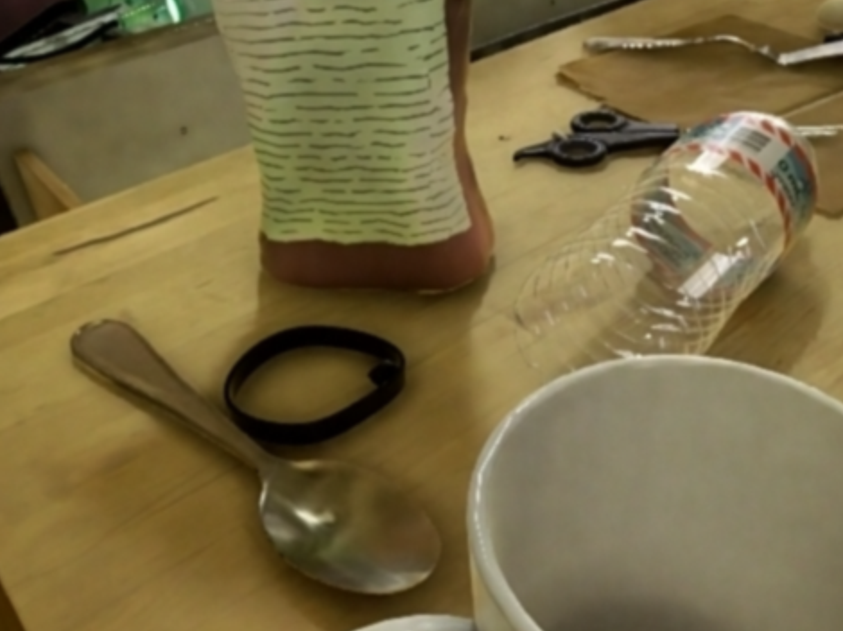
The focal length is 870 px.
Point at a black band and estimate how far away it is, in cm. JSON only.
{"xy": [391, 370], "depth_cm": 31.5}
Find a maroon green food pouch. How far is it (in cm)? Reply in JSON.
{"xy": [363, 180], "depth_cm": 33.3}
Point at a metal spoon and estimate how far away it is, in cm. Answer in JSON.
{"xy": [399, 549], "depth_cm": 25.5}
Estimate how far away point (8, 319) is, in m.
0.368
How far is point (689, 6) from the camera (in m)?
0.628
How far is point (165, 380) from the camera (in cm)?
32.5
